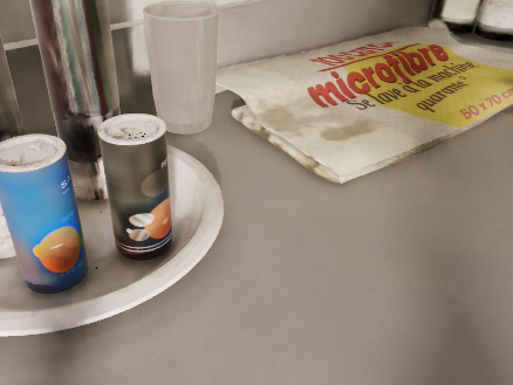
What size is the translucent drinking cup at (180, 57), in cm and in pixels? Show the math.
Real size: about 13.2 cm
Endpoints: (180, 1), (180, 133)
Apparent size = 133 - 1 = 132 px
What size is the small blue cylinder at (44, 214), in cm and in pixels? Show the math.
Real size: about 9.7 cm
Endpoints: (20, 135), (68, 289)
Apparent size = sqrt((68 - 20)^2 + (289 - 135)^2) = 161 px
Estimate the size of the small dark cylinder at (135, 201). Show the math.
Real size: about 9.7 cm
Endpoints: (130, 113), (139, 260)
Apparent size = sqrt((139 - 130)^2 + (260 - 113)^2) = 147 px
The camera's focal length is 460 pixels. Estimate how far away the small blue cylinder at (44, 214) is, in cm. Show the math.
Depth = focal length * real size / apparent size = 460 * 9.7 / 161 = 27.7 cm
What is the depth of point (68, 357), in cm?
24.8
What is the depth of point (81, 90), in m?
0.32
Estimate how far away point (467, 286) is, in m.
0.30
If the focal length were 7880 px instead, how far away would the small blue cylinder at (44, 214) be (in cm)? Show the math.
Depth = focal length * real size / apparent size = 7880 * 9.7 / 161 = 474.8 cm
